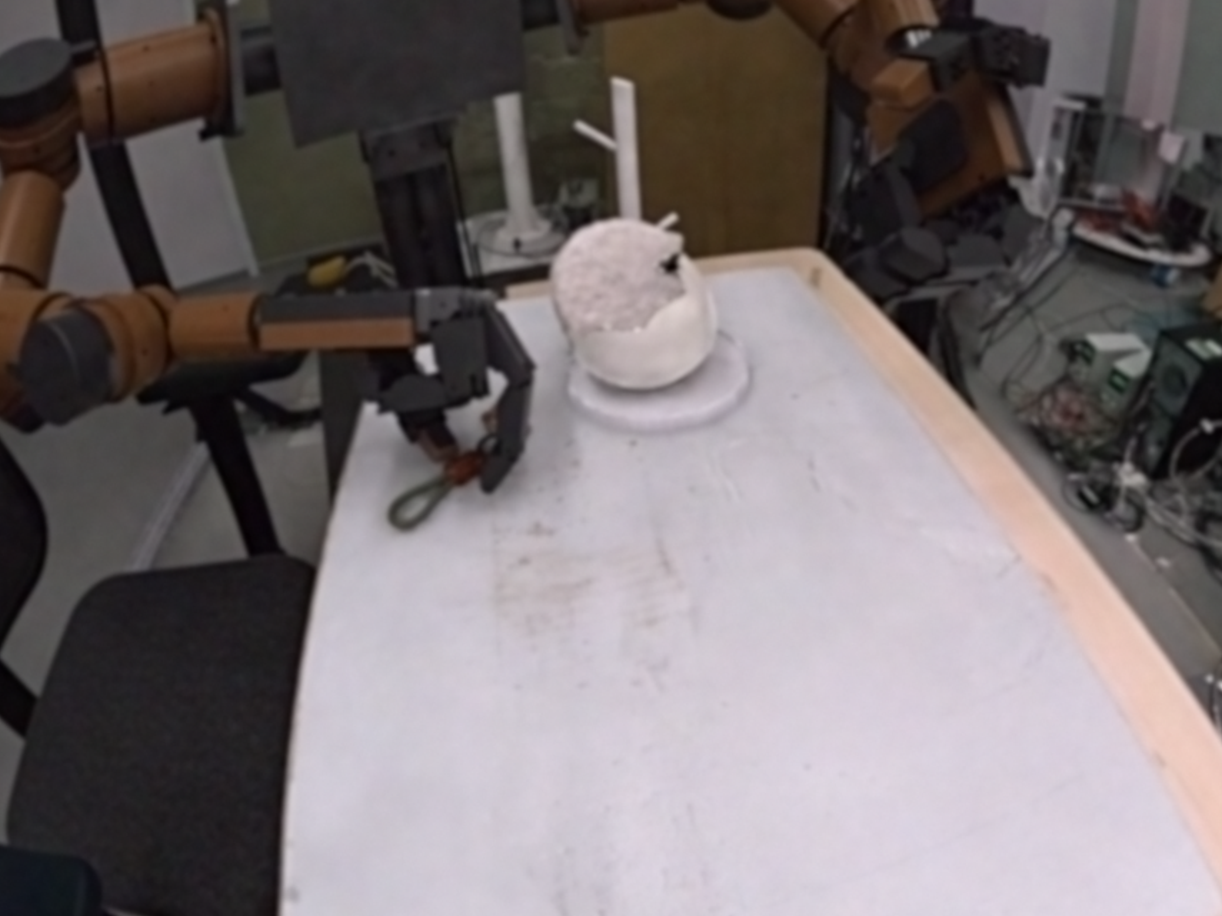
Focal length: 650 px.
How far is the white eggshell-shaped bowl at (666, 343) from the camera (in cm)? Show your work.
True size ≈ 11.7 cm
Edges: (606, 380), (707, 287)
Size in pixels = √((707 - 606)² + (380 - 287)²) = 137 px
Depth = focal length · true size / size in pixels = 650 · 11.7 / 137 = 55.5 cm
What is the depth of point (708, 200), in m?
2.154
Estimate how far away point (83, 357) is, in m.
0.292
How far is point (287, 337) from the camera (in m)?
0.358
